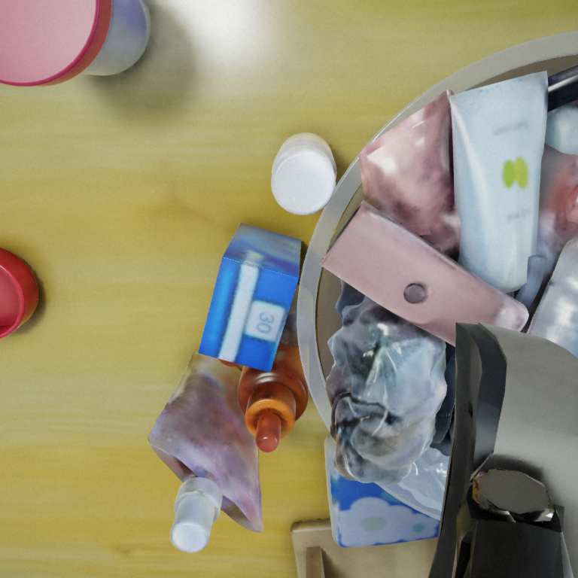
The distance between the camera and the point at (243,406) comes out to 29 centimeters.
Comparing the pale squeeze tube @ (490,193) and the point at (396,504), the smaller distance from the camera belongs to the pale squeeze tube @ (490,193).
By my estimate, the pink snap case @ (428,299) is 24 centimeters from the camera.
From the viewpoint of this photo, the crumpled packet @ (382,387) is 25 centimeters away.
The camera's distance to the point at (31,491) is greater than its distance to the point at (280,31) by 10 centimeters.
